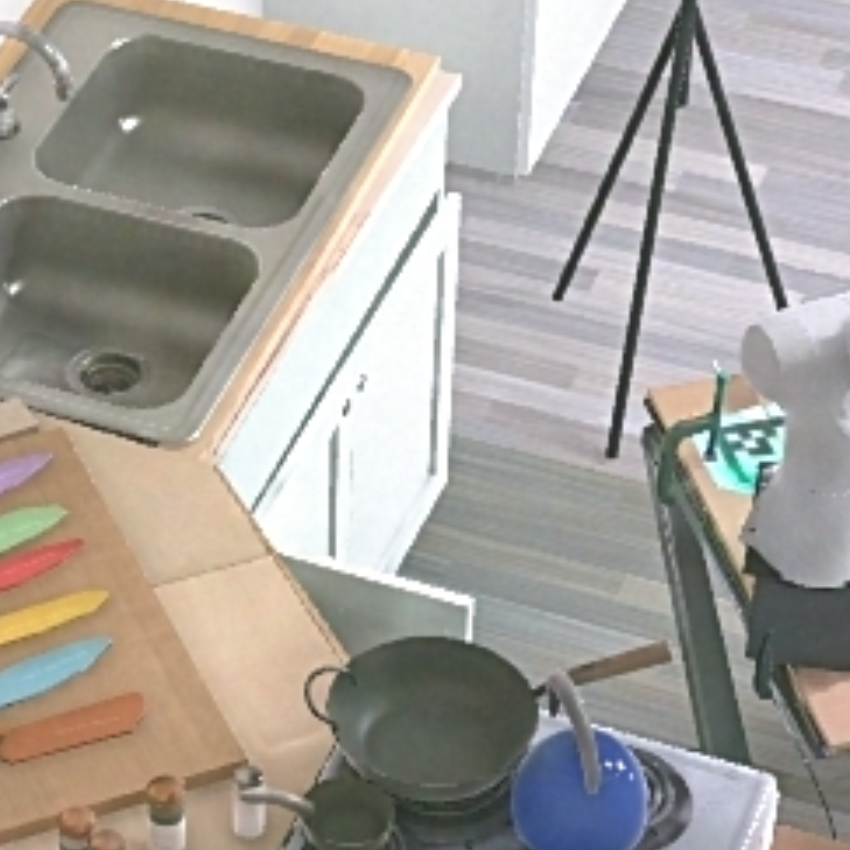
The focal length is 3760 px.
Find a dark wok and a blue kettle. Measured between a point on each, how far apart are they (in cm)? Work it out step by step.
Dark wok: pixel (407, 725), depth ≈ 438.8 cm
Blue kettle: pixel (557, 834), depth ≈ 418.0 cm
Difference in the image plane ≈ 17.3 cm
Depth difference = 438.8 - 418.0 = 20.8 cm
Straight-line distance = √(difference in the image plane² + depth difference²) = √(17.3² + 20.8²) = 27.1 cm
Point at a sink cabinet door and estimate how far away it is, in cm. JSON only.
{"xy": [418, 379], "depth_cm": 569.4}
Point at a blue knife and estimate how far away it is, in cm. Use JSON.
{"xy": [8, 694], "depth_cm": 448.0}
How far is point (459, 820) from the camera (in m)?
4.294
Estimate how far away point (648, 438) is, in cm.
506.1
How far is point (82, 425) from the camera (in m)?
4.920
